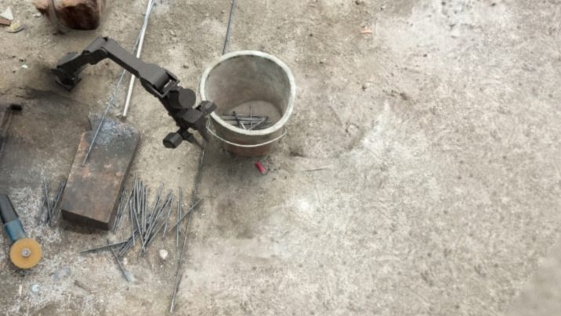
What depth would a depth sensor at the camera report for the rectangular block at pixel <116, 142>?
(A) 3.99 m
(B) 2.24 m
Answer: A
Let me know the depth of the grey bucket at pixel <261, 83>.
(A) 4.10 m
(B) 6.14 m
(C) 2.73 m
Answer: A
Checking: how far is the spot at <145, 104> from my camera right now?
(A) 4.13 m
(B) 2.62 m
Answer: A
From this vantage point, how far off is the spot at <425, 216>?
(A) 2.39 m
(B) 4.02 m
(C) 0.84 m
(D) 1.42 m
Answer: B
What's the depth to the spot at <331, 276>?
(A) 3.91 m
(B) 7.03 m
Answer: A
